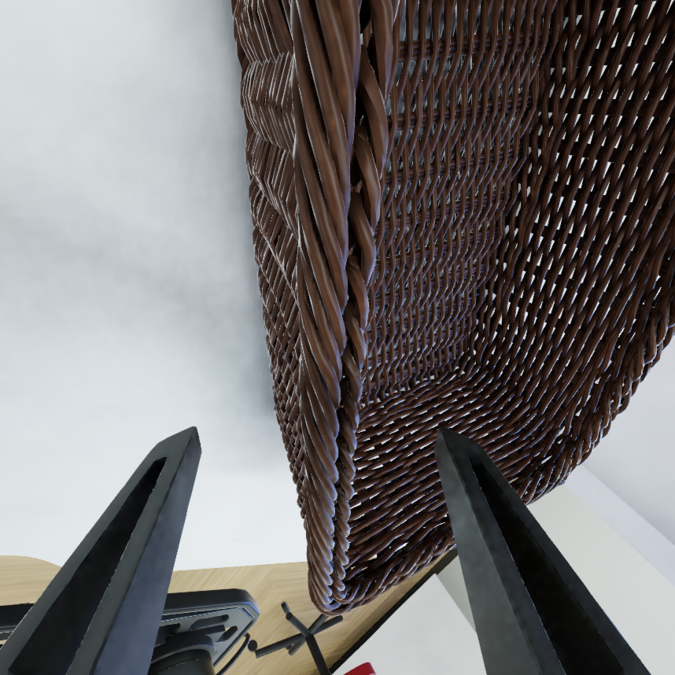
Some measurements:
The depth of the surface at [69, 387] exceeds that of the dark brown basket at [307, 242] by 10 cm.
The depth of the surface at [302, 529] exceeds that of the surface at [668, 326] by 15 cm.
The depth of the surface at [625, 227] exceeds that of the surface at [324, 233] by 13 cm.
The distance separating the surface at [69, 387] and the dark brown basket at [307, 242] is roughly 15 cm.
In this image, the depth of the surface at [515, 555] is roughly 8 cm.
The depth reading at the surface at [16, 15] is 12 cm.
